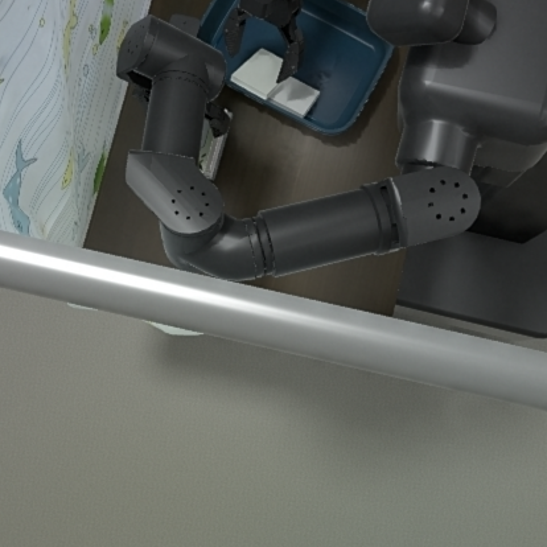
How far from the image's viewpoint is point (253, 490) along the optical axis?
213.2 cm

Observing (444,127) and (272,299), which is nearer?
(272,299)

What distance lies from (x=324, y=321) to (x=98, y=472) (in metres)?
2.087

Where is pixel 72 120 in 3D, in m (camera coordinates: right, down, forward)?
(-0.322, -0.246, 1.245)

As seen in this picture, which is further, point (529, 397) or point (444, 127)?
point (444, 127)

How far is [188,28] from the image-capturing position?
1.198 m

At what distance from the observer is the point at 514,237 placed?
5.819 feet

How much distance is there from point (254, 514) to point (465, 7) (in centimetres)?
160.9

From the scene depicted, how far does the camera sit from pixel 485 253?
1834 millimetres

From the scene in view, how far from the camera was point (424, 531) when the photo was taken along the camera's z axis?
82.23 inches

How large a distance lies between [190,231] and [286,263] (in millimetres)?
125

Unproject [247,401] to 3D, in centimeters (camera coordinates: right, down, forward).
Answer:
(-6.9, 35.3, 215.9)

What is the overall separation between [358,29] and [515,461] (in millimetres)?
1273

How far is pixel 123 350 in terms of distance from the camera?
2.198 metres

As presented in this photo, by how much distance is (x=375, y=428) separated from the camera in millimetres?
2127

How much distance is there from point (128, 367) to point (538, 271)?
44.85 inches

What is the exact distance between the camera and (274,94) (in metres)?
1.438

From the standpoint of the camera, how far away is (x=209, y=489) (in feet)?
7.022

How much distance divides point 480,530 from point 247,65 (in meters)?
1.403

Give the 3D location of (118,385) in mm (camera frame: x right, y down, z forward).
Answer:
(-430, 309, 2188)
